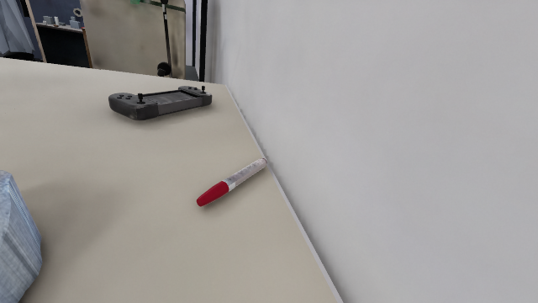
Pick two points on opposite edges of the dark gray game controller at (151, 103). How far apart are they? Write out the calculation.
Physical size ≈ 21.4 cm
Endpoints: (111, 108), (211, 97)
Size in the image = √((211 − 111)² + (108 − 97)²) = 101 px
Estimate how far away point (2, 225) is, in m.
0.132
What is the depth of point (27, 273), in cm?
14.5
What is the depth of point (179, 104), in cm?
46.1
